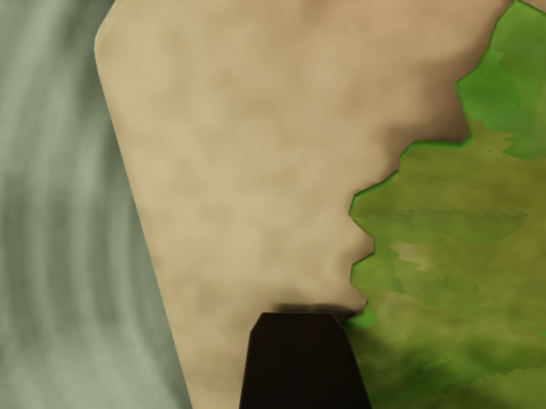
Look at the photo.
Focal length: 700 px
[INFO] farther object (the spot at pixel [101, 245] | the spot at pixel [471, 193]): The spot at pixel [101, 245].
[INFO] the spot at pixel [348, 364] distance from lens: 0.088 meters.
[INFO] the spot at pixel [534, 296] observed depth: 0.094 meters.
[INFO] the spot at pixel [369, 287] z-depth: 0.095 meters.
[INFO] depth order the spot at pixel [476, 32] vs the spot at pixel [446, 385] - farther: The spot at pixel [446, 385].
